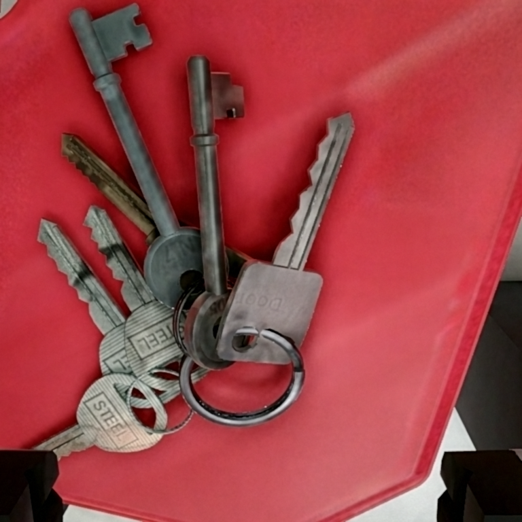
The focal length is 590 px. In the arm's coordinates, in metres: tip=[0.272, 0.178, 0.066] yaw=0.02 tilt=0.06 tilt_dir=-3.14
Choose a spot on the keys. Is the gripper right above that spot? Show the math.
Keys: pixel (258, 306)
Where the gripper would land: (265, 361)
Gap right in the picture ≈ -0.001 m
Gap up in the picture ≈ 0.015 m
Picture right, in the arm's axes = (cos(yaw), sin(yaw)) = (cos(0.02), sin(0.02)) = (1.000, 0.020)
Picture up, in the arm's axes = (-sin(yaw), cos(yaw)) = (-0.020, 1.000)
Move = gap right * picture right + gap up * picture up = -0.001 * (1.000, 0.020) + 0.015 * (-0.020, 1.000) = (-0.001, 0.015) m
Target = tip + move = (0.272, 0.178) + (-0.001, 0.015) = (0.271, 0.193) m
Length of the move = sqrt((-0.001)^2 + 0.015^2) = 0.015 m
Lined up (within 0.02 m)? 0.015 < 0.02, so yes
